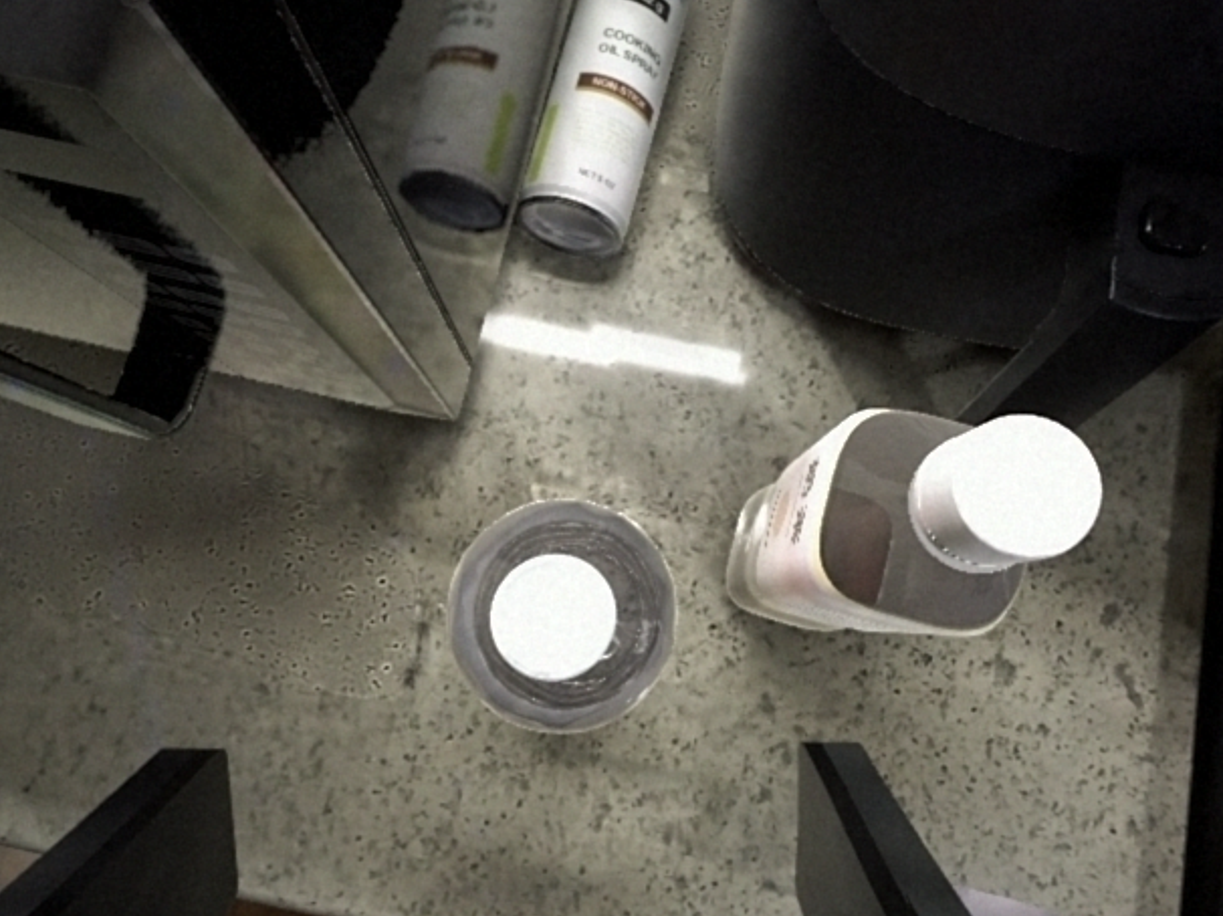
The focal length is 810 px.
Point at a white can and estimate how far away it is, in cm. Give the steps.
Position in the image: (636, 29)
Edges: (569, 28), (673, 57)
Size in the image = √((673 − 569)² + (57 − 28)²) = 108 px
Actual size ≈ 5.1 cm
Distance = focal length × actual size ÷ size in the image = 810 × 5.1 ÷ 108 = 38.2 cm
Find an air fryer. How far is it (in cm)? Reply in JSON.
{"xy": [1139, 263], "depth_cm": 23.6}
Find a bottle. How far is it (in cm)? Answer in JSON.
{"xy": [864, 559], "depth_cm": 20.8}
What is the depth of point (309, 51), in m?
0.17
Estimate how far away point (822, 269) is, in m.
0.35
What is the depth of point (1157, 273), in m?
0.24
